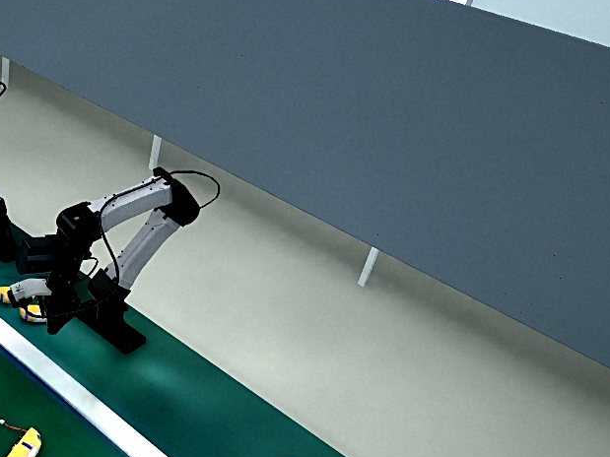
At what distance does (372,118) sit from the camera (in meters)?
0.659

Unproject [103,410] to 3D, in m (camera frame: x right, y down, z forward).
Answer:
(-0.413, 0.373, 1.110)

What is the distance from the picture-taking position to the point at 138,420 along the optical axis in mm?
1119

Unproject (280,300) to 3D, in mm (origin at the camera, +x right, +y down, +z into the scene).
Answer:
(-136, 392, 2964)

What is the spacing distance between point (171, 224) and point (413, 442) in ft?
5.291

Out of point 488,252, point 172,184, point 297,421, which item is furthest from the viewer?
point 297,421

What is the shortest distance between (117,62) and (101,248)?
2.254m

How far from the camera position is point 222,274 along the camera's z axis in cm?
302.4

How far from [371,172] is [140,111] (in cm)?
39.3

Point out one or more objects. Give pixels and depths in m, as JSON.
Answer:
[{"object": "yellow shell", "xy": [32, 444], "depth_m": 0.984}, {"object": "white rail", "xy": [132, 438], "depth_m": 1.073}]

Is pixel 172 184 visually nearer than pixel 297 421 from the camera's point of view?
Yes

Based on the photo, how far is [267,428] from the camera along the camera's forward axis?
1.200 metres

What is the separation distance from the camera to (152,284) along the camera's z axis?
2.763 meters

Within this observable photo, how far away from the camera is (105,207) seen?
3.666ft

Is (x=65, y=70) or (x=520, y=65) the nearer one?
(x=520, y=65)

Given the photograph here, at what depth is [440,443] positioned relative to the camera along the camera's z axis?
239.0cm

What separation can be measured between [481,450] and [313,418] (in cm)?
75.3

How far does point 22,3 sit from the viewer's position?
90.3cm
